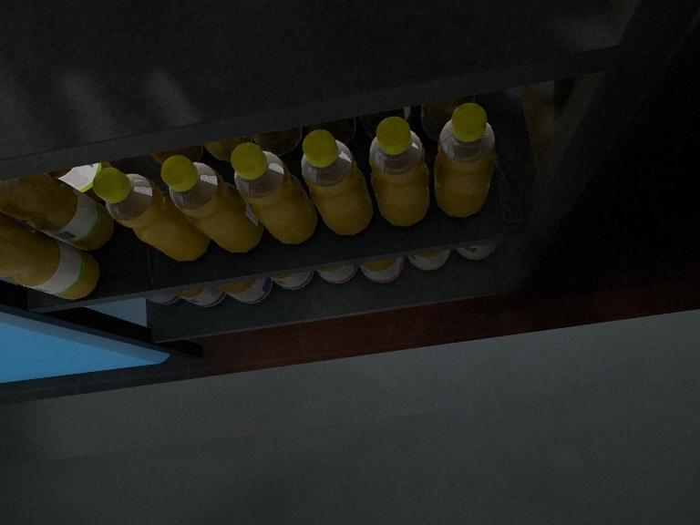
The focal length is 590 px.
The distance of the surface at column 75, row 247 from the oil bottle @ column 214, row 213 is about 23 cm.
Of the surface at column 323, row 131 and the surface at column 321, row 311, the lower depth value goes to the surface at column 323, row 131.
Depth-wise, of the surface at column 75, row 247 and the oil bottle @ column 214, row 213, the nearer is the oil bottle @ column 214, row 213.
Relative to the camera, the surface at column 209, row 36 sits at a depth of 38 cm.
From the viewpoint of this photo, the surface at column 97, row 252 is 76 cm away.
